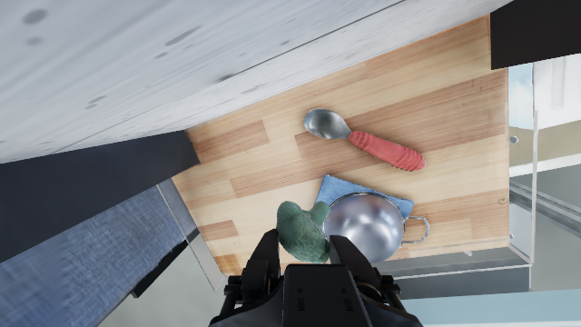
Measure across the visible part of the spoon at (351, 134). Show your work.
True size ≈ 13.4 cm
Opposite edges: (305, 115), (425, 164)
Size in the image = √((425 − 305)² + (164 − 115)²) = 130 px
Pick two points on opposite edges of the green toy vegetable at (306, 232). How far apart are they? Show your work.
True size ≈ 3.3 cm
Opposite edges: (278, 232), (322, 232)
Size in the image = 322 − 278 = 44 px
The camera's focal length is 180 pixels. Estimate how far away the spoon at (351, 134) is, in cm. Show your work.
Distance from the camera = focal length × true size ÷ size in the image = 180 × 13.4 ÷ 130 = 18.6 cm
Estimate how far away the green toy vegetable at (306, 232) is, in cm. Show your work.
Distance from the camera = focal length × true size ÷ size in the image = 180 × 3.3 ÷ 44 = 13.5 cm
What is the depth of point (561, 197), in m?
0.644
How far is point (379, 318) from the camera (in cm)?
8.3
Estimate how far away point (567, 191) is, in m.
0.634
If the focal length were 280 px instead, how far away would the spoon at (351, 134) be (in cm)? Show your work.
Distance from the camera = focal length × true size ÷ size in the image = 280 × 13.4 ÷ 130 = 28.9 cm
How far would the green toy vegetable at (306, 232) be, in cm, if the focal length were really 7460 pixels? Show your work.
Distance from the camera = focal length × true size ÷ size in the image = 7460 × 3.3 ÷ 44 = 559.5 cm
